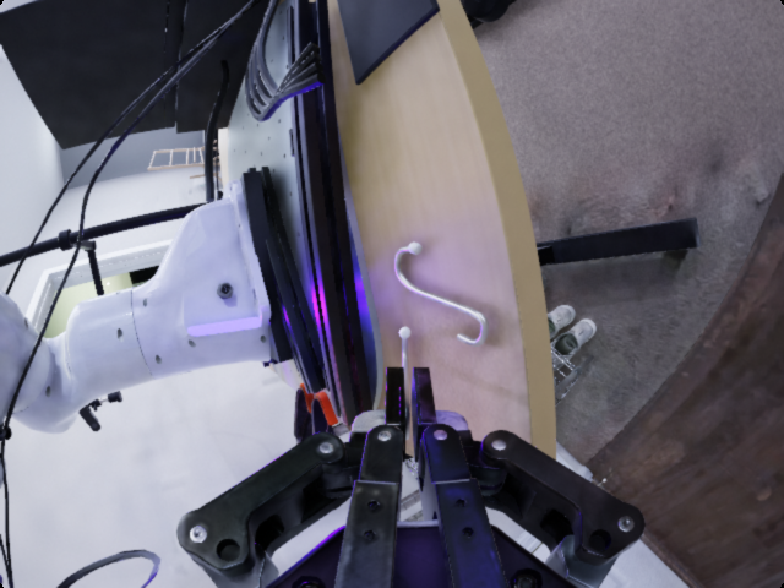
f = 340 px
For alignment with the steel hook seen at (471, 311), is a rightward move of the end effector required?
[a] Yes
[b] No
[a]

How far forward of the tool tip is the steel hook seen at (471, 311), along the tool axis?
1.7 cm.

